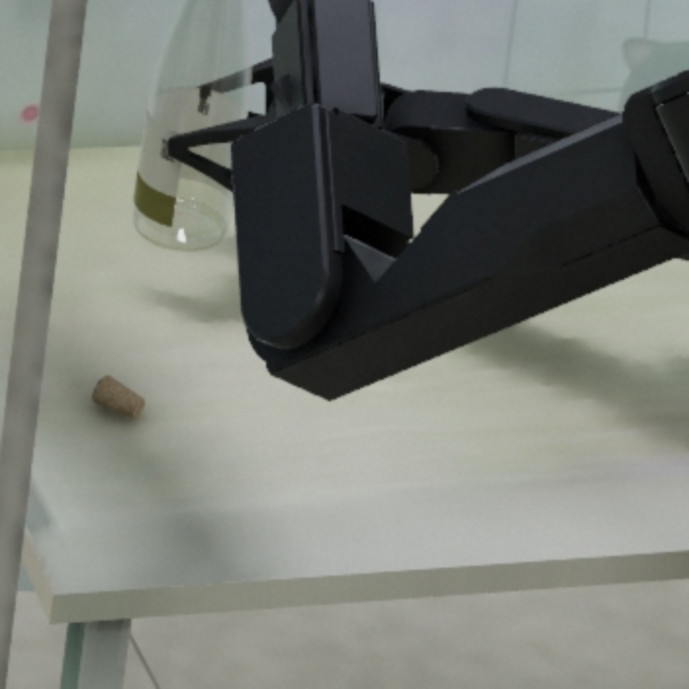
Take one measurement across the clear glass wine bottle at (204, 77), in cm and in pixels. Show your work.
Real span ≈ 7.2 cm
Edges: (154, 70), (250, 85)
Span in the image = √((250 - 154)² + (85 - 70)²) = 97 px
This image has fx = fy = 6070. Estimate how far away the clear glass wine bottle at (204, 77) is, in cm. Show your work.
Distance from the camera = focal length × real span / span in the image = 6070 × 7.2 / 97 = 450.6 cm
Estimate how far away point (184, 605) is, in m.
4.22
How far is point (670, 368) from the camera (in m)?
4.55
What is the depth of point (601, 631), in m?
5.57
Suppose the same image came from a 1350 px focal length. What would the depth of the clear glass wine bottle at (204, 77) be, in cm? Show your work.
Distance from the camera = focal length × real span / span in the image = 1350 × 7.2 / 97 = 100.2 cm
